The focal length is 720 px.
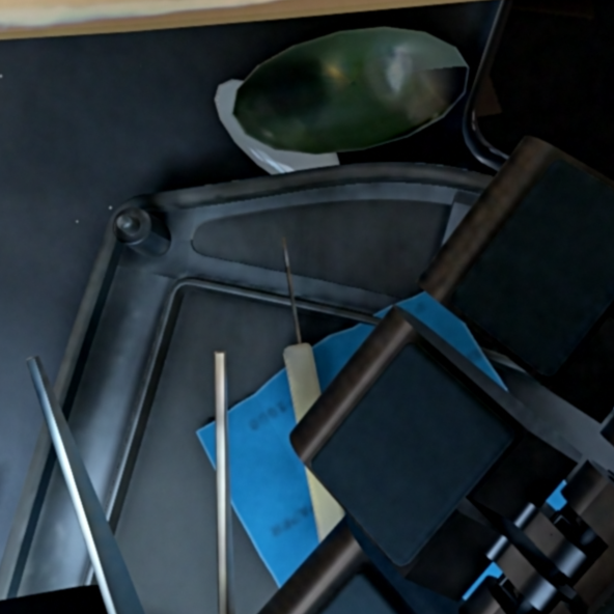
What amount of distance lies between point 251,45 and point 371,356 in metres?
0.140

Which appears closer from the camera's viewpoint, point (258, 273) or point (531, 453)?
point (531, 453)

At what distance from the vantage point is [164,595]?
20.0 centimetres

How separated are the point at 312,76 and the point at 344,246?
0.153 ft

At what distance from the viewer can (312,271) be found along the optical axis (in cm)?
19.9

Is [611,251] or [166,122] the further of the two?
[166,122]

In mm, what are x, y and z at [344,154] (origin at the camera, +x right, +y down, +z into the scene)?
(11, -45, 206)

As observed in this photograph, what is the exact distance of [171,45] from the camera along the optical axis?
209mm

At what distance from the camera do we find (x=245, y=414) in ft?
0.652

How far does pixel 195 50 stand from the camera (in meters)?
0.209

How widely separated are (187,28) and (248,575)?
156mm

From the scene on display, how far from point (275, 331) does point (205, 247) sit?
3.0 centimetres

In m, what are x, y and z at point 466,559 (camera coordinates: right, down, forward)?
(0.020, 0.032, 0.094)

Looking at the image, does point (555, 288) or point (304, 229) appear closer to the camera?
point (555, 288)

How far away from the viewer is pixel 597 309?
3.14 inches

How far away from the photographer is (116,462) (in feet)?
0.658

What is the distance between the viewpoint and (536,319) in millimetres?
83

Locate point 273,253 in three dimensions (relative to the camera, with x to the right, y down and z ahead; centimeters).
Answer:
(-0.9, -1.5, 19.8)

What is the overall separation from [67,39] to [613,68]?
6.10 inches

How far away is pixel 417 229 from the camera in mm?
193

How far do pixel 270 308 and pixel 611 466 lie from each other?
103mm
